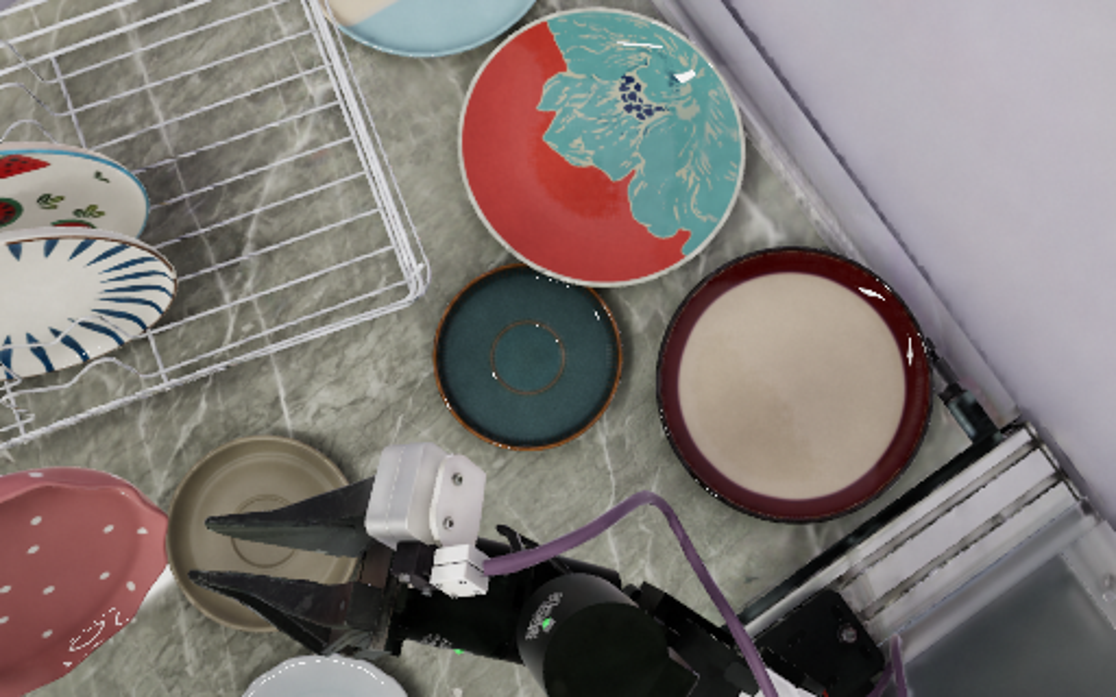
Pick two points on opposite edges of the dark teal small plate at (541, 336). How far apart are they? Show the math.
Physical size ~ 14.1 cm
Opposite edges: (437, 329), (614, 392)
Size in the image = sqrt((614 - 437)**2 + (392 - 329)**2) = 188 px
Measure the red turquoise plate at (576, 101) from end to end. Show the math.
Physical size ~ 21.6 cm
Opposite edges: (499, 45), (701, 248)
Size in the image = sqrt((701 - 499)**2 + (248 - 45)**2) = 286 px
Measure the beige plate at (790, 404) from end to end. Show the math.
Physical size ~ 20.7 cm
Opposite edges: (695, 285), (893, 483)
Size in the image = sqrt((893 - 695)**2 + (483 - 285)**2) = 280 px
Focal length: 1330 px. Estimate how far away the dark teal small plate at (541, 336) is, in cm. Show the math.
Depth = focal length * physical size / size in the image = 1330 * 14.1 / 188 = 99.8 cm
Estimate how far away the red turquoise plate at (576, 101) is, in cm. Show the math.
Depth = focal length * physical size / size in the image = 1330 * 21.6 / 286 = 100.4 cm
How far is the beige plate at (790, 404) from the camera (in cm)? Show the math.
Depth = focal length * physical size / size in the image = 1330 * 20.7 / 280 = 98.3 cm
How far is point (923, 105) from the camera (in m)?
0.853
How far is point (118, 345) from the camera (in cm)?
98.6
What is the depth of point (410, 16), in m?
1.028
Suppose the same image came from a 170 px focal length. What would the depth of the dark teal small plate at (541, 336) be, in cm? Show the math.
Depth = focal length * physical size / size in the image = 170 * 14.1 / 188 = 12.8 cm
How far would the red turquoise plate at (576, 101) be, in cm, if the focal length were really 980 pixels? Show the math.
Depth = focal length * physical size / size in the image = 980 * 21.6 / 286 = 74.0 cm
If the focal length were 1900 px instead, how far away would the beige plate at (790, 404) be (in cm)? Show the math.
Depth = focal length * physical size / size in the image = 1900 * 20.7 / 280 = 140.5 cm
